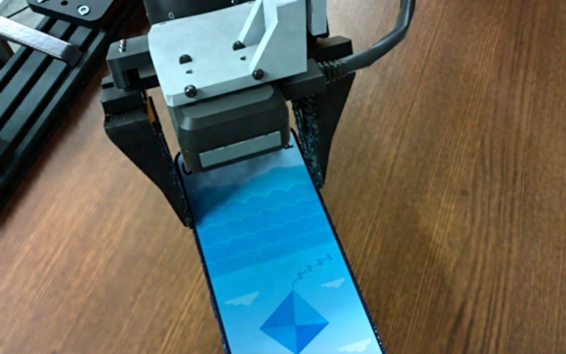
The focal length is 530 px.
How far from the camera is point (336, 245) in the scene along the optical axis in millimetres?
288

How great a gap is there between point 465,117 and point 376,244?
0.452ft

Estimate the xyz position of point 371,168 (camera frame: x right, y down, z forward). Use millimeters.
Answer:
(69, -7, 410)

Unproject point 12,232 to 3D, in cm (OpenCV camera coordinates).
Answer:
(-19.4, 4.0, 38.0)

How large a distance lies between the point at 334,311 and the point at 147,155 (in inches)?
4.77

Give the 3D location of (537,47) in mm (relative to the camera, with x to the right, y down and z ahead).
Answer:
(226, -115, 472)

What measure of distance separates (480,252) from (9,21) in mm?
402

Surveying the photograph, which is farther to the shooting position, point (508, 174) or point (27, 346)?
point (508, 174)

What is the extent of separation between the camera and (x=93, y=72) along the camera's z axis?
443mm

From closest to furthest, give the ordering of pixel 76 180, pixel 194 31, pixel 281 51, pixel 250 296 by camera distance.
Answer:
pixel 281 51, pixel 194 31, pixel 250 296, pixel 76 180

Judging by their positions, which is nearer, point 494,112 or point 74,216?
point 74,216

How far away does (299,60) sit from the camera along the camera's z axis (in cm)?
18.6

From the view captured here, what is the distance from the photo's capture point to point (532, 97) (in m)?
0.445

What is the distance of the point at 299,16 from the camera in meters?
0.174

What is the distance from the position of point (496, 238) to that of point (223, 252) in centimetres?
21.2

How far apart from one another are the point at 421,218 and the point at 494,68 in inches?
6.46

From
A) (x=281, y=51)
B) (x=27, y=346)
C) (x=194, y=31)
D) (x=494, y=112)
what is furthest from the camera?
(x=494, y=112)

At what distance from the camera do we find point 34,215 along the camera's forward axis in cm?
38.6

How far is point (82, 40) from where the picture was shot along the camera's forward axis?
44.0 cm

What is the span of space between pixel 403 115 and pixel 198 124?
11.24 inches

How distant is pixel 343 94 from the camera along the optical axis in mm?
262

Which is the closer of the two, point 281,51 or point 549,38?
point 281,51

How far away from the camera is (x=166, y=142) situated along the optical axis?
0.289 m
